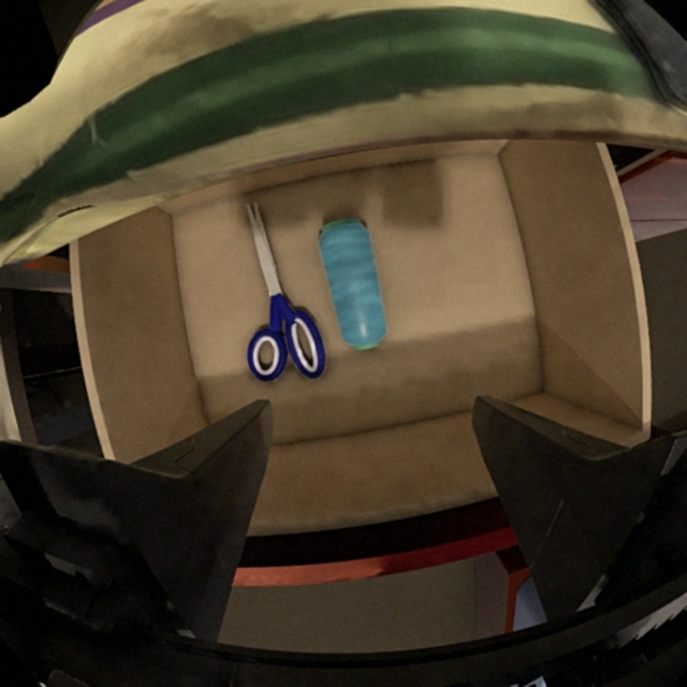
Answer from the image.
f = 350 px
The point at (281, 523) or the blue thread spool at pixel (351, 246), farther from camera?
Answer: the blue thread spool at pixel (351, 246)
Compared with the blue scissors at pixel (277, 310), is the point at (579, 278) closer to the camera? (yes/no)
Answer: yes
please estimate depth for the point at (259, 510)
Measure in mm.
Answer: 223 mm
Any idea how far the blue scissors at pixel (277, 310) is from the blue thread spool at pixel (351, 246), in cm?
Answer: 10.0 cm
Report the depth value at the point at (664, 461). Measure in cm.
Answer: 3.7 cm
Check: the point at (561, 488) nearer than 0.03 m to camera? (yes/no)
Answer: no
